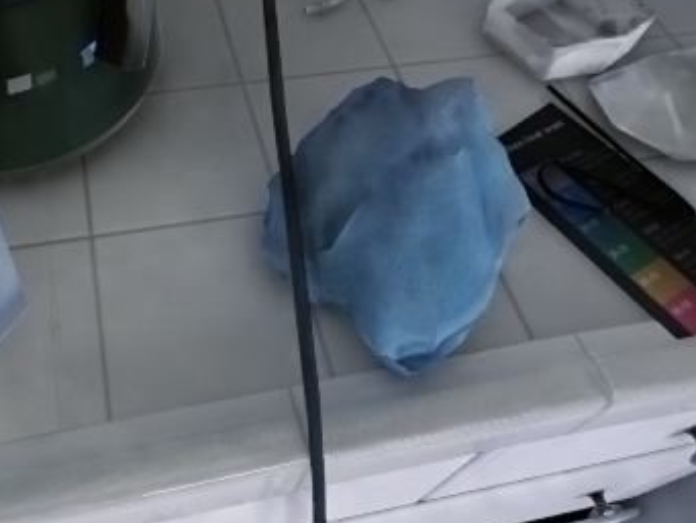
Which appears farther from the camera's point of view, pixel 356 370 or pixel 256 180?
pixel 256 180

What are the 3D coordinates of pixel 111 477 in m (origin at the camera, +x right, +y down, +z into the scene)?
(-0.109, 0.097, 0.279)

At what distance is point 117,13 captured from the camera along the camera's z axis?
30.3 cm

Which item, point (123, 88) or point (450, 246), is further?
point (123, 88)

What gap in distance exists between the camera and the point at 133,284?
33.5 cm

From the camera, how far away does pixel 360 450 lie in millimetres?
315

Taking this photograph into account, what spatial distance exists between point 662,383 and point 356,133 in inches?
8.00

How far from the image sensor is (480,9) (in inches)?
20.77

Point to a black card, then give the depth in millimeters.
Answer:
(629, 244), 419 millimeters

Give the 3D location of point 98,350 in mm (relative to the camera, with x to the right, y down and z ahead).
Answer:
(-129, 45, 312)

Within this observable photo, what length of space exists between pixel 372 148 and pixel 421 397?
12.5cm

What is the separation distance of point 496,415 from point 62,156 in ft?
0.89

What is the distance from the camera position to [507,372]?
354 millimetres

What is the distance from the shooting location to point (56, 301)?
0.32m

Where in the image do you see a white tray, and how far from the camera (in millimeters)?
(556, 33), 517 millimeters

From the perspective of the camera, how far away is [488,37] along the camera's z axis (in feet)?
1.66

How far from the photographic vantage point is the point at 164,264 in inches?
13.63

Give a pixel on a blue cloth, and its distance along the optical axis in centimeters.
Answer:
[392,193], 30.0 centimeters

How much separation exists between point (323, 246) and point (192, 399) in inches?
3.88

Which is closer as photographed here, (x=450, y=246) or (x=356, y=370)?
(x=450, y=246)
